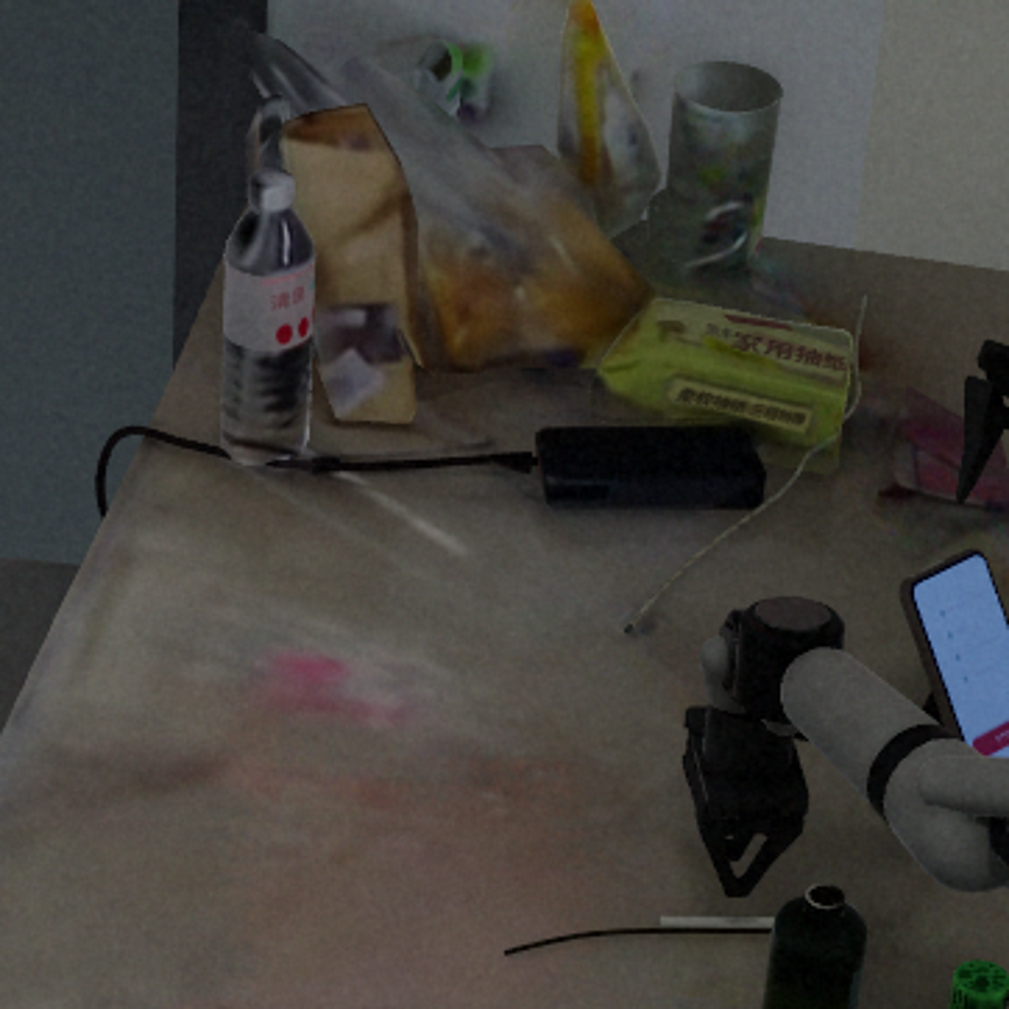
Q1. Between the translucent cylindrical container and the dark green bottle at pixel (795, 965), which is nearer the lens?
A1. Should be the dark green bottle.

Q2. Guess the length of the translucent cylindrical container. Roughly is fine.
A2. Around 17 cm, longest side.

Q3. How wide is the translucent cylindrical container, so I know how far to open the claw? Roughly is fine.
A3. Somewhere near 8 cm.

Q4. How long would a straight line from the dark green bottle at pixel (795, 965) to the yellow green package at pixel (795, 372) be? Roughly is fine.
A4. Close to 69 cm.

Q5. How much distance separates the camera from the yellow green package at pixel (795, 372)? Roughly is fine.
A5. The camera is 324 cm from the yellow green package at pixel (795, 372).

